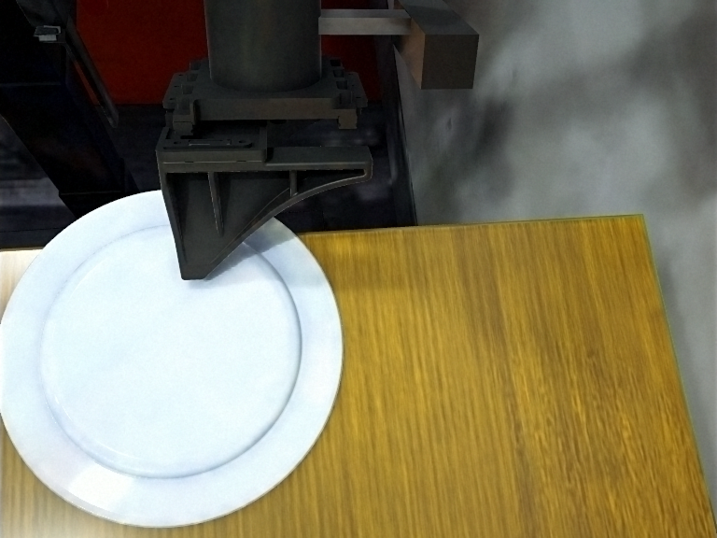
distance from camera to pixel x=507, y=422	38.1 centimetres
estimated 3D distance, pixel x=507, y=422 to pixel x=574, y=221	13.6 centimetres
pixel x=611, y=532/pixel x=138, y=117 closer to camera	pixel x=611, y=532
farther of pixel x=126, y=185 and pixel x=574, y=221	pixel x=126, y=185
